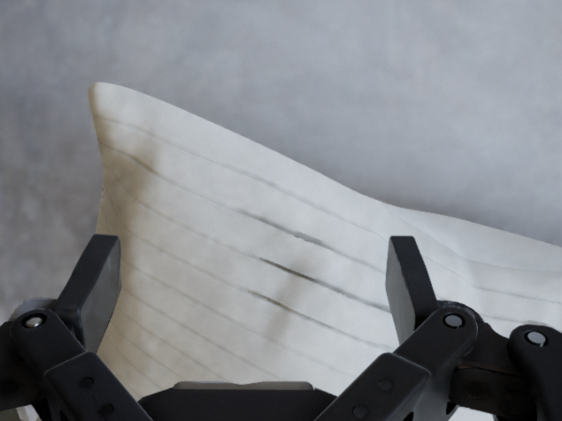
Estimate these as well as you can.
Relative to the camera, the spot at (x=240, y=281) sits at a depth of 0.210 m.
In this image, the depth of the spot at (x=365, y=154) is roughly 0.329 m.
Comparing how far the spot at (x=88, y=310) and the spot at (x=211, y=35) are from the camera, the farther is the spot at (x=211, y=35).
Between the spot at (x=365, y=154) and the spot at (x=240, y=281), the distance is 0.146 m.
